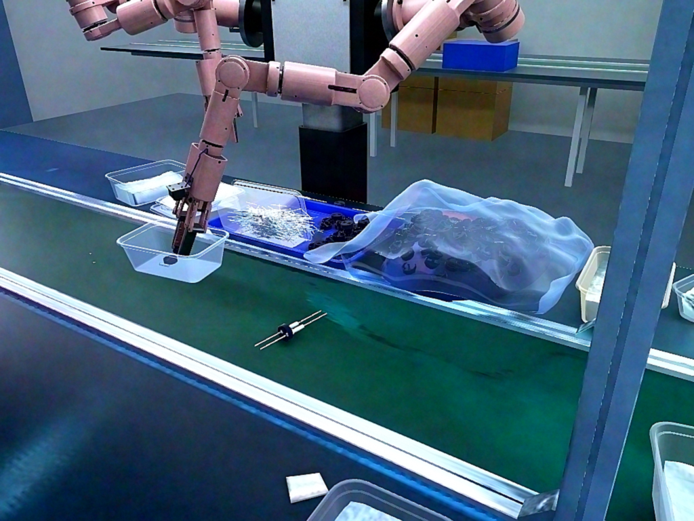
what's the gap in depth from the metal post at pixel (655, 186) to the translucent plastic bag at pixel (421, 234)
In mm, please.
511 millimeters
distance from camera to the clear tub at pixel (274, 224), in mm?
1064 millimeters
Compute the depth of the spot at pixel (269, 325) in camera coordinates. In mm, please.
897 millimeters
